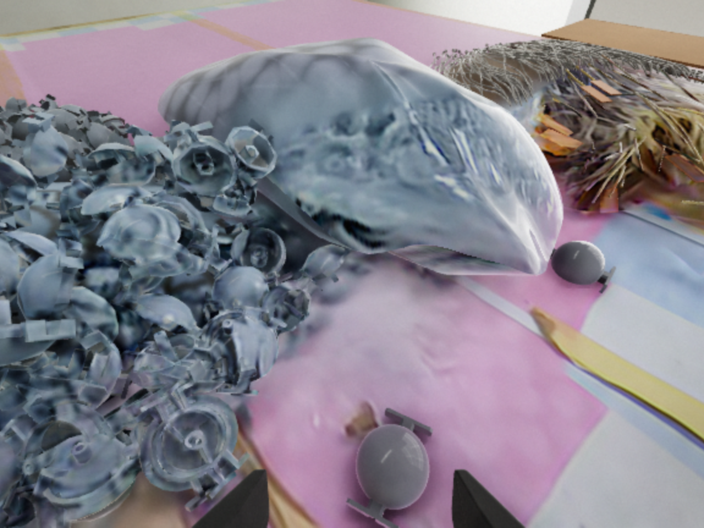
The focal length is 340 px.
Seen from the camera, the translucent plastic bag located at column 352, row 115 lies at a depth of 15.4 centimeters.
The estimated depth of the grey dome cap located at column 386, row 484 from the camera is 10.1 centimeters.
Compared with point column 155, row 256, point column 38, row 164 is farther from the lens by 4.0 centimeters.
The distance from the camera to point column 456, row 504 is 8.1 centimeters.
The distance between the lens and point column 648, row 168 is 19.8 centimeters.
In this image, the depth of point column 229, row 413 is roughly 11.2 centimeters.
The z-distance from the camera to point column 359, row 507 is 10.4 centimeters.
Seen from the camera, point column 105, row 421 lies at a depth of 10.3 centimeters.
